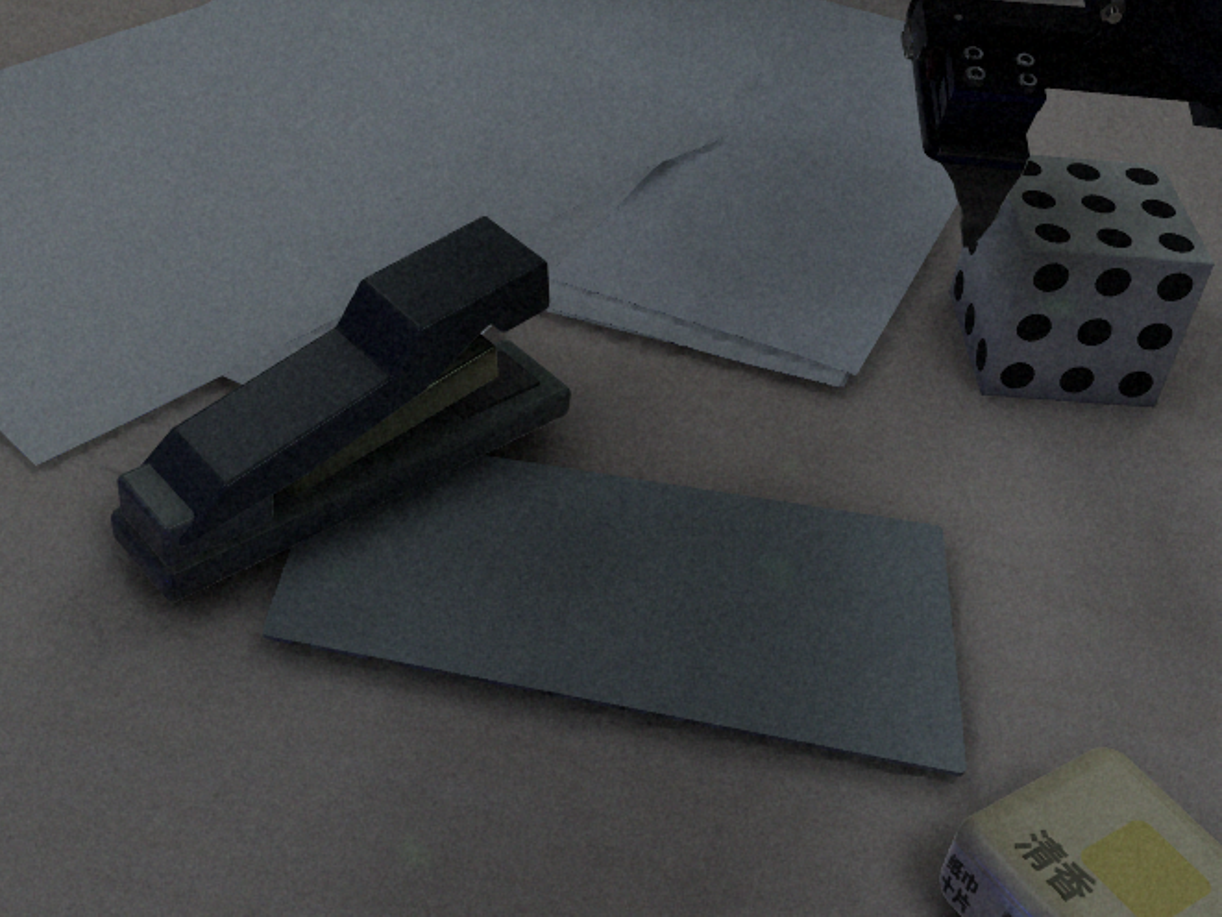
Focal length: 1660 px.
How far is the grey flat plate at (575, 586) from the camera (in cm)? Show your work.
Actual size ≈ 16.9 cm
Edge pixels: (327, 528), (955, 652)
Size in the image = √((955 - 327)² + (652 - 528)²) = 640 px
Distance from the camera = focal length × actual size / size in the image = 1660 × 16.9 / 640 = 43.8 cm
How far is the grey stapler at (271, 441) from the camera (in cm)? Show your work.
Actual size ≈ 13.1 cm
Edge pixels: (111, 522), (550, 302)
Size in the image = √((550 - 111)² + (522 - 302)²) = 491 px
Distance from the camera = focal length × actual size / size in the image = 1660 × 13.1 / 491 = 44.3 cm
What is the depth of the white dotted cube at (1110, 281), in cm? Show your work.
Actual size ≈ 8.2 cm
Edge pixels: (955, 270), (1203, 289)
Size in the image = √((1203 - 955)² + (289 - 270)²) = 249 px
Distance from the camera = focal length × actual size / size in the image = 1660 × 8.2 / 249 = 54.7 cm
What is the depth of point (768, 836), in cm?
39.0
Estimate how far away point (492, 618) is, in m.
0.43
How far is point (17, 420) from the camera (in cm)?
47.7
